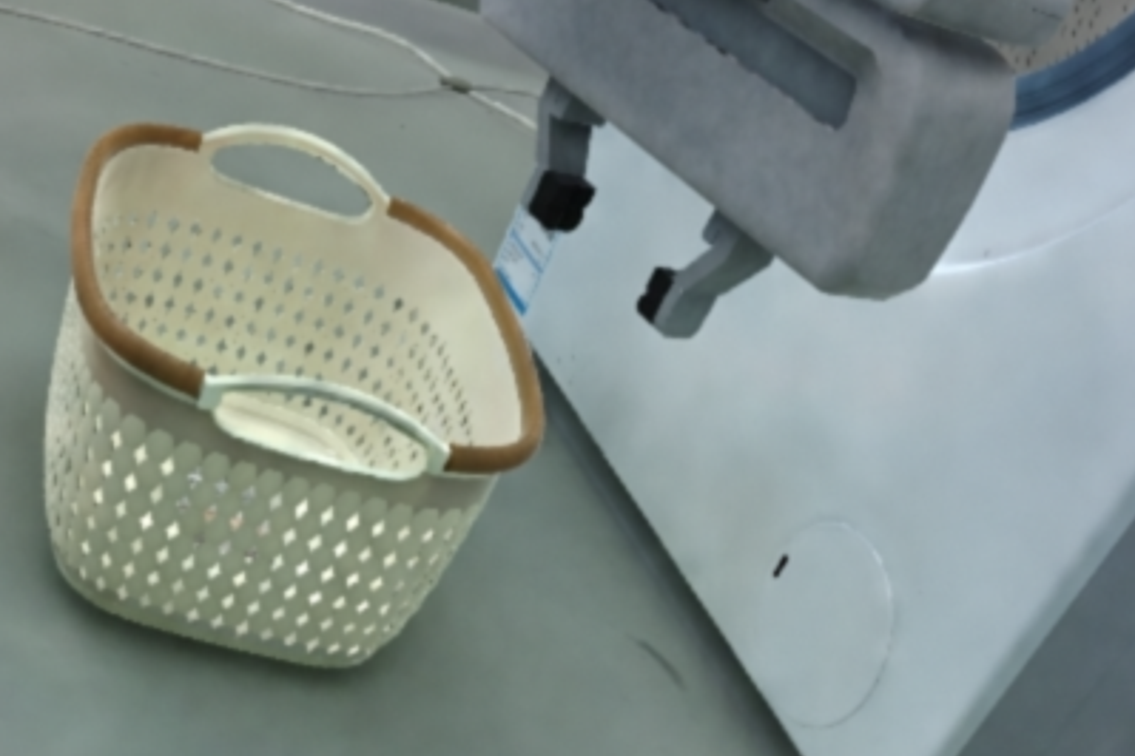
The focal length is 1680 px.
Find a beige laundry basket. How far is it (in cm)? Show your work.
Position in the image: (237, 541)
Endpoints: (54, 365), (543, 426)
Span in pixels = √((543 − 54)² + (426 − 365)²) = 493 px
Actual span ≈ 23.2 cm
Distance from the camera = focal length × actual span ÷ span in pixels = 1680 × 23.2 ÷ 493 = 79.1 cm
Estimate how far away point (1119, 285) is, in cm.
73.5
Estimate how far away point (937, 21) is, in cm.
44.6
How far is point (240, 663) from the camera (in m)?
0.821
